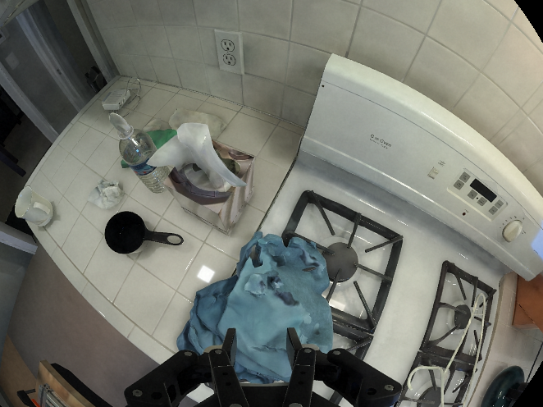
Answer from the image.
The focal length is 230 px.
For this image, is the patterned tissue box at 191,182 less than 60 centimeters away from the camera?
A: Yes
B: No
Answer: A: Yes
For this image, is the white crumpled tissue at 110,196 less than 70 centimeters away from the camera?
A: No
B: Yes
Answer: B: Yes
For this image, is the black handled container at 122,237 less than 23 centimeters away from the camera?
A: Yes
B: No
Answer: B: No
For this image, is the stove grate at 345,331 less than 48 centimeters away from the camera?
A: No
B: Yes
Answer: B: Yes
For this image, is the point at 27,89 less than 50 centimeters away from the camera?
A: No
B: Yes
Answer: A: No
For this image, is the point at 184,304 less than 20 centimeters away from the camera?
A: Yes
B: No
Answer: B: No
Which sits in front relative to the camera, the point at 135,48 or the point at 354,120?
A: the point at 354,120
B: the point at 135,48
Answer: A: the point at 354,120
